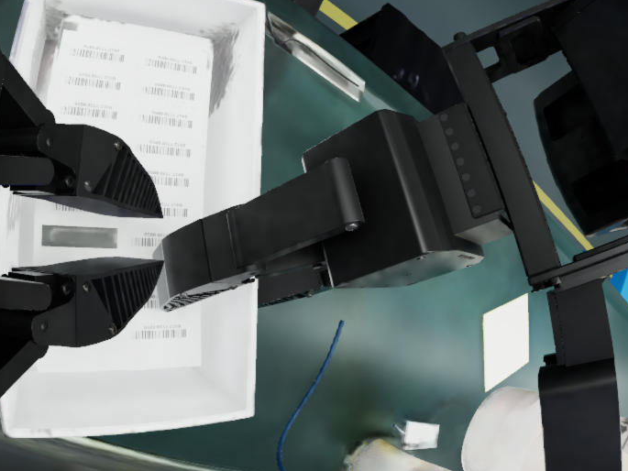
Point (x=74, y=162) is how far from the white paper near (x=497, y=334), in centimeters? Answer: 47.9 cm
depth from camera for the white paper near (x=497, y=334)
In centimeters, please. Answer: 47.5 cm
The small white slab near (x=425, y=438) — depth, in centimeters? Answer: 40.6 cm
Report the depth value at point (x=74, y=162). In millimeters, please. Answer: 114 mm
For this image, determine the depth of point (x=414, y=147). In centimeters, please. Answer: 14.9 cm
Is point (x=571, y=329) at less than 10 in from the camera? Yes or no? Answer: yes
